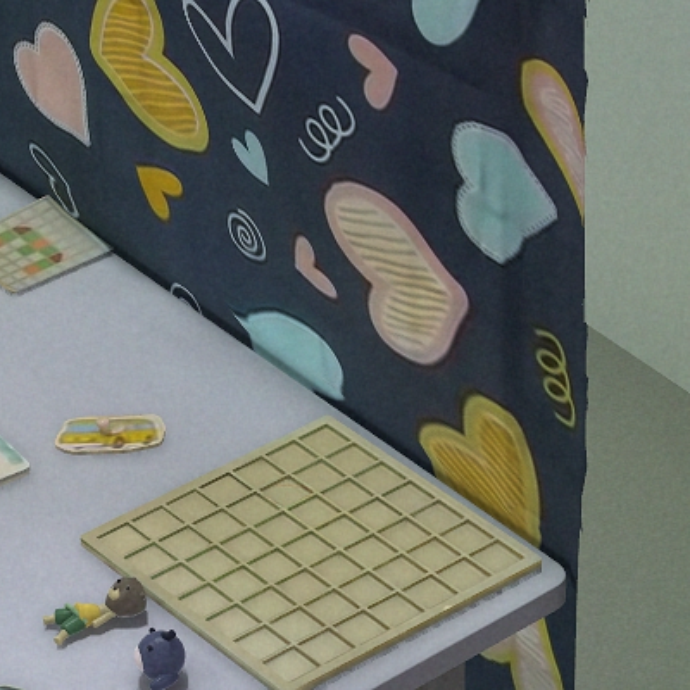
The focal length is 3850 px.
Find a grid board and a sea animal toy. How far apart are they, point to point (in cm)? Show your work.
Grid board: at (249, 561), depth ≈ 252.3 cm
Sea animal toy: at (161, 646), depth ≈ 241.4 cm
Offset in the image plane ≈ 7.5 cm
Depth offset = 252.3 - 241.4 = 10.9 cm
Distance = √(offset in the image plane² + depth offset²) = √(7.5² + 10.9²) = 13.2 cm
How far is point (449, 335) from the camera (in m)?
2.513
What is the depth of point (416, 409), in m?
2.583
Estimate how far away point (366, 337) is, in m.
2.591
